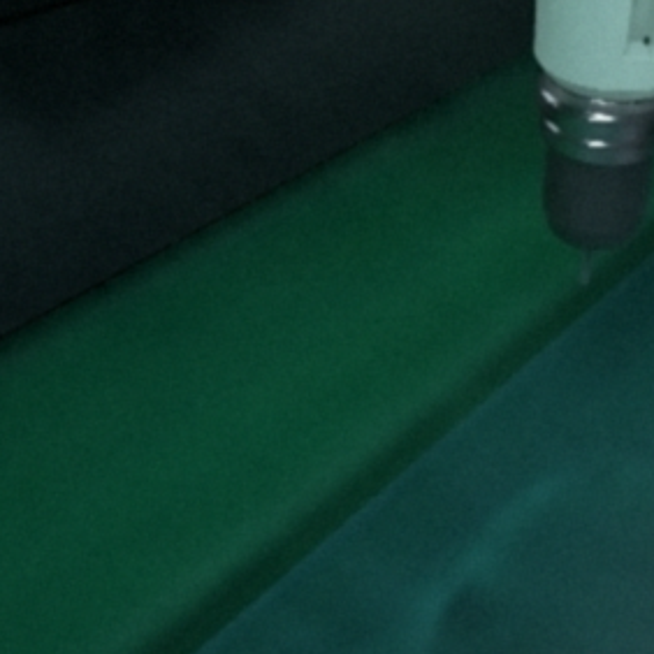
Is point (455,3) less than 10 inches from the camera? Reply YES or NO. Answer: NO
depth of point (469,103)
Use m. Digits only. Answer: 0.447
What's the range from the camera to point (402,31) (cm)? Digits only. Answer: 49.2
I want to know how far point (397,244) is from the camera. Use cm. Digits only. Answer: 37.7
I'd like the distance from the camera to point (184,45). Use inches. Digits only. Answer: 18.7
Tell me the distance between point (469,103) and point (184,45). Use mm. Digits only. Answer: 135
